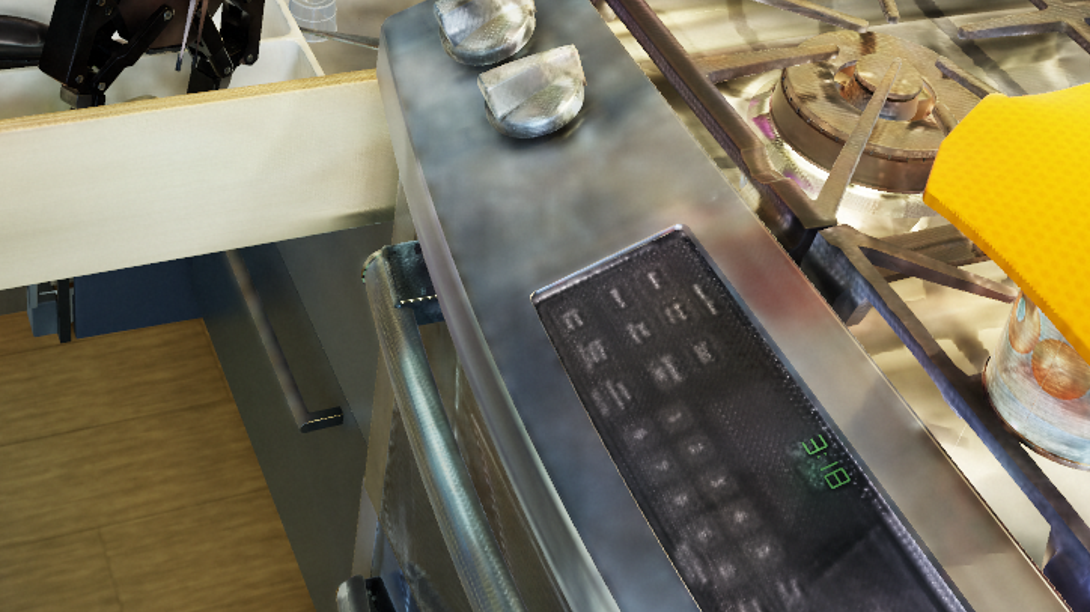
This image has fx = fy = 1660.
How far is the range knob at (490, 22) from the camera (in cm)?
90.5
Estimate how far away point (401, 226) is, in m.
1.024
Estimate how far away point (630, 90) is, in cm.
85.6
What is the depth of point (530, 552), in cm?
90.4
